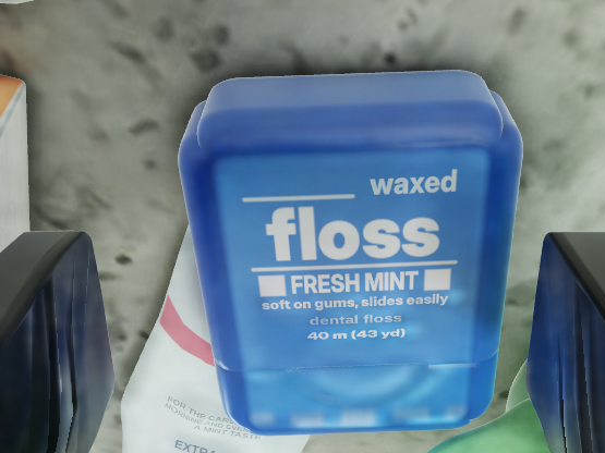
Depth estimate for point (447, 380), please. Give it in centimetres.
~10.0 cm
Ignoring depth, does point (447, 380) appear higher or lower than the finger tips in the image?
Lower
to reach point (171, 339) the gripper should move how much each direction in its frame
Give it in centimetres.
2.6 cm to the left, then 2.2 cm down, then 2.5 cm forward
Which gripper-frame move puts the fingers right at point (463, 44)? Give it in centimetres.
1.8 cm to the right, then 2.7 cm up, then 1.5 cm forward
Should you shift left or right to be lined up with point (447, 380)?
Right
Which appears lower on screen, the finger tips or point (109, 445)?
Point (109, 445)
